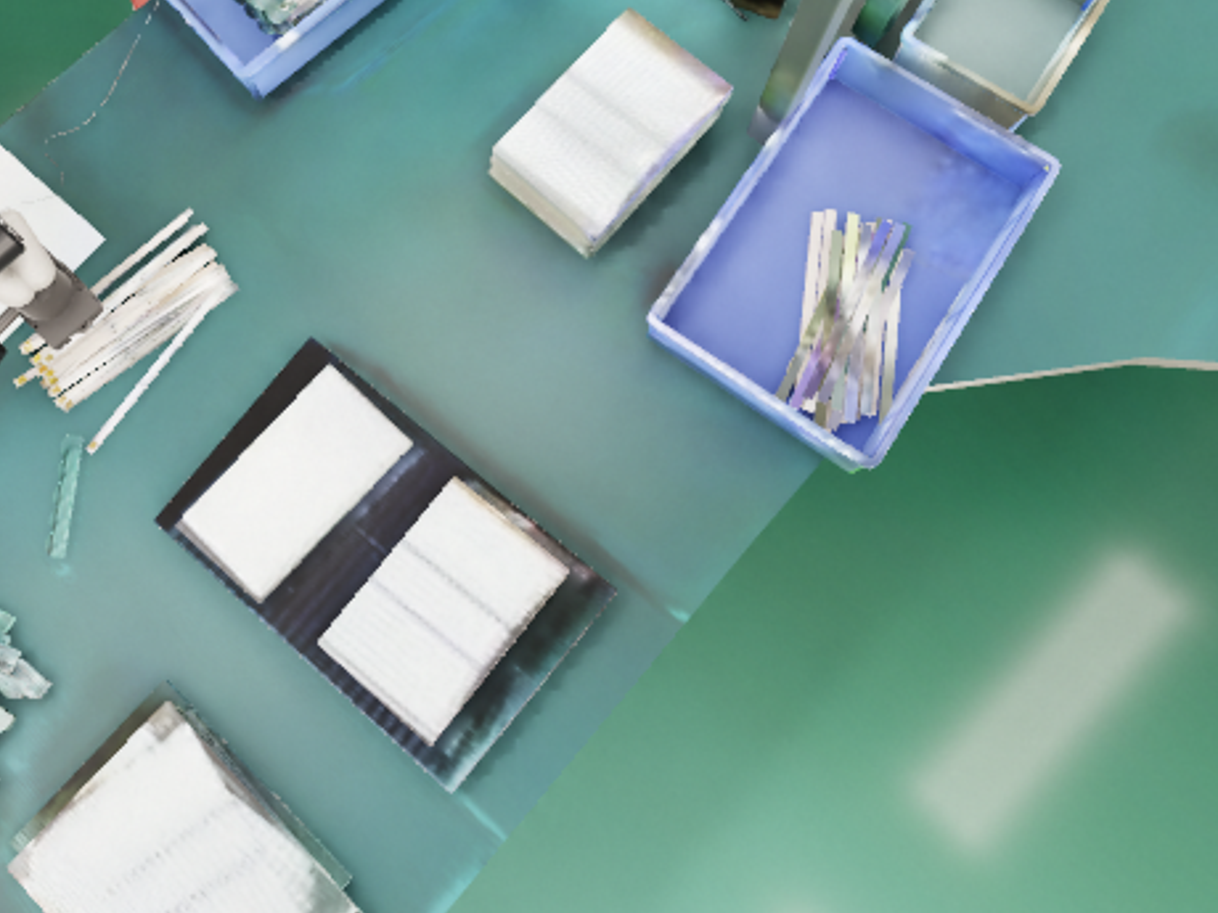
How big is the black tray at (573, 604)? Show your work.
Real span ≈ 42.6 cm
Edges: (225, 434), (534, 691)
Apparent span = √((534 − 225)² + (691 − 434)²) = 402 px
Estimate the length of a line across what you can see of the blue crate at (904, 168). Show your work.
Real span ≈ 28.9 cm
Edges: (739, 184), (966, 323)
Apparent span = √((966 − 739)² + (323 − 184)²) = 266 px
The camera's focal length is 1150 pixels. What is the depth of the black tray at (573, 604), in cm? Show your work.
Depth = focal length × real span ÷ apparent span = 1150 × 42.6 ÷ 402 = 121.9 cm
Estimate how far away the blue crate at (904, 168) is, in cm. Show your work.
Depth = focal length × real span ÷ apparent span = 1150 × 28.9 ÷ 266 = 124.9 cm
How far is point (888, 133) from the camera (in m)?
1.391
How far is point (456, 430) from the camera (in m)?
1.292
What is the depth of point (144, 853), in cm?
113.8
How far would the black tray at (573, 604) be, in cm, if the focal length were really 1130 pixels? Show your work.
Depth = focal length × real span ÷ apparent span = 1130 × 42.6 ÷ 402 = 119.7 cm
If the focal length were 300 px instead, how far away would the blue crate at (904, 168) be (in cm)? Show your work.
Depth = focal length × real span ÷ apparent span = 300 × 28.9 ÷ 266 = 32.6 cm
